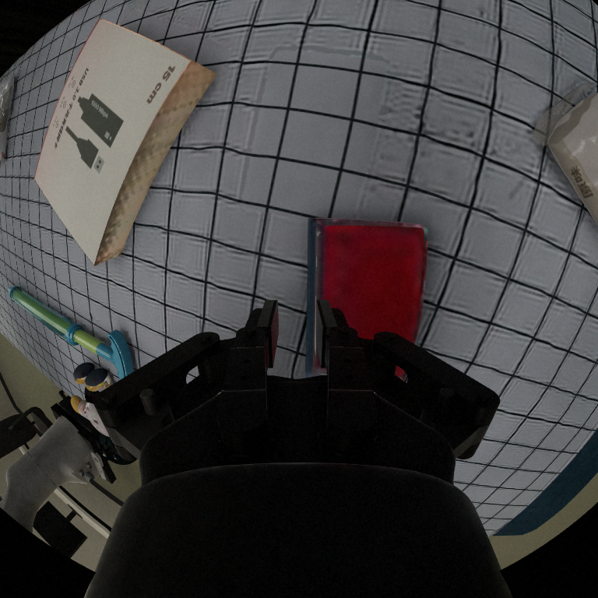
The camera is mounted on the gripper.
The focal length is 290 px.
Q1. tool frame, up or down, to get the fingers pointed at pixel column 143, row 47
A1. Up

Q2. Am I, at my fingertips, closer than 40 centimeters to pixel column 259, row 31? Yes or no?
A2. Yes

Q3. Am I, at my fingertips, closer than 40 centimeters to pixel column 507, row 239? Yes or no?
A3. Yes

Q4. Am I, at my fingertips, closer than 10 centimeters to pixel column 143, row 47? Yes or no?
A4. No

